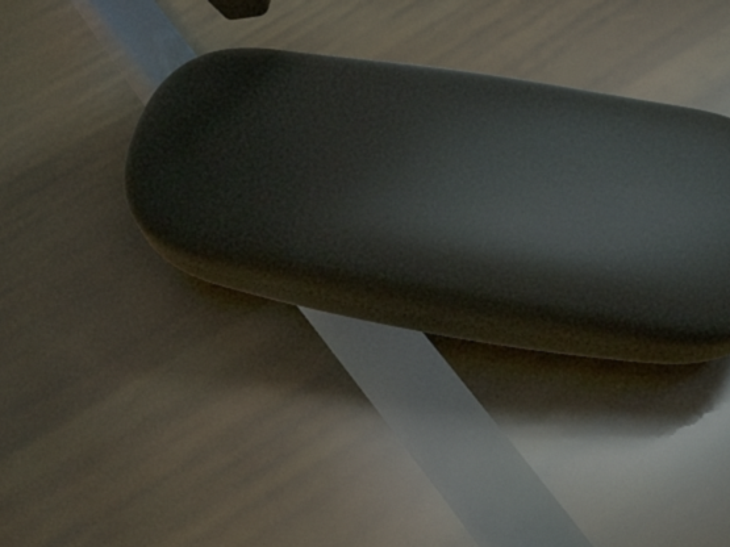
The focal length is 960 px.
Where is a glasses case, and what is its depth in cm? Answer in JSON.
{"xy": [610, 274], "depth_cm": 20.8}
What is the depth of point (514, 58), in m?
0.28
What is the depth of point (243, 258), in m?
0.22
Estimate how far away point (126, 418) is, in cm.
24.0
